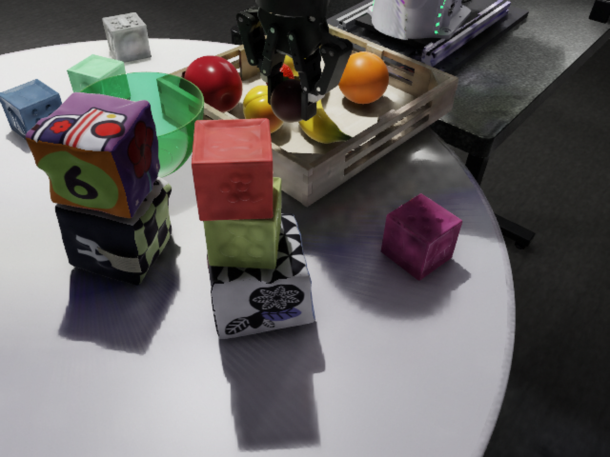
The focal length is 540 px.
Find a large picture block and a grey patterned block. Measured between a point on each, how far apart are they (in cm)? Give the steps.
Large picture block: pixel (87, 136), depth: about 43.0 cm
Grey patterned block: pixel (128, 41), depth: about 84.4 cm
Offset across the image: about 24.2 cm
Depth offset = 84.4 - 43.0 = 41.4 cm
Total distance = sqrt(offset across the image^2 + depth offset^2) = sqrt(24.2^2 + 41.4^2) = 48.0 cm
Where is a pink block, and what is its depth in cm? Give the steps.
Location: (413, 231)
Edge pixels: (398, 264), (441, 206)
Size in pixels = sqrt((441 - 398)^2 + (264 - 206)^2) = 72 px
True size: about 7.3 cm
Depth = focal length * true size / size in pixels = 540 * 7.3 / 72 = 54.8 cm
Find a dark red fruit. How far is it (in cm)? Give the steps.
Location: (287, 106)
Edge pixels: (286, 79), (286, 122)
Size in pixels = 122 - 79 = 43 px
True size: about 4.8 cm
Depth = focal length * true size / size in pixels = 540 * 4.8 / 43 = 60.3 cm
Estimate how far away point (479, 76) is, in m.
1.007
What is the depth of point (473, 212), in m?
0.620
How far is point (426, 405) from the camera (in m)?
0.444
